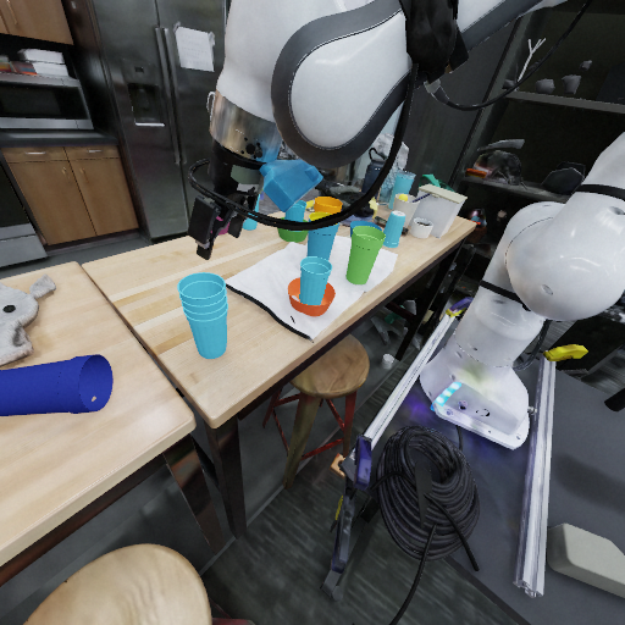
Q1. Distance from camera: which is greater, the orange bowl seen at <326, 300> or pixel <371, 488>?
A1. orange bowl seen at <326, 300>

Q2. Which is farther away in this picture, pixel <324, 547> or the stool seen at <344, 371>?
A2. pixel <324, 547>

Q3. What depth does the camera see the dark blue cup seen at <20, 390> at (metres)?
A3. 0.392

Q4. How much extra depth does the grey block seen at <568, 551> have over pixel <484, 26> (metres)?
A4. 0.195

